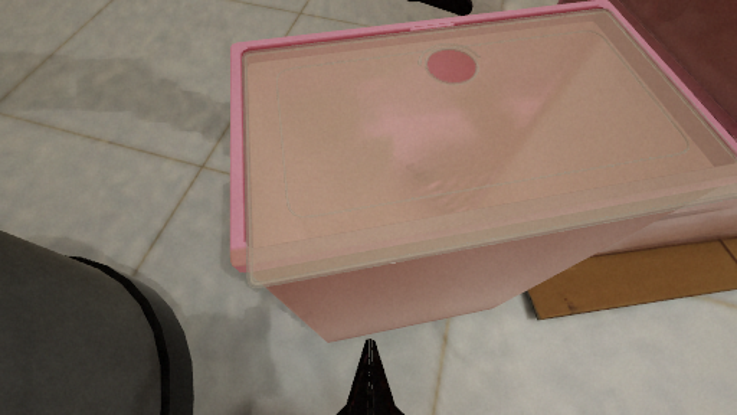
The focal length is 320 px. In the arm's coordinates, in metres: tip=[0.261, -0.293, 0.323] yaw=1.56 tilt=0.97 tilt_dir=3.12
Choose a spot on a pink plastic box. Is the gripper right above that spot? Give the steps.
Pink plastic box: at (501, 195)
Going straight down, the gripper lands at: (367, 361)
Error right in the picture ≈ 0.049 m
Error up in the picture ≈ 0.046 m
Picture right, in the arm's axes = (cos(yaw), sin(yaw)) = (cos(1.56), sin(1.56)) = (0.011, 1.000)
Picture up, in the arm's axes = (-sin(yaw), cos(yaw)) = (-1.000, 0.011)
Move = error right · picture right + error up · picture up = 0.049 · (0.011, 1.000) + 0.046 · (-1.000, 0.011) = (-0.045, 0.050) m
Goal = tip + move = (0.261, -0.293) + (-0.045, 0.050) = (0.216, -0.243) m
Length of the move = √((-0.045)² + 0.050²) = 0.067 m
Lined up (within 0.02 m)? 0.067 ≥ 0.02, so no
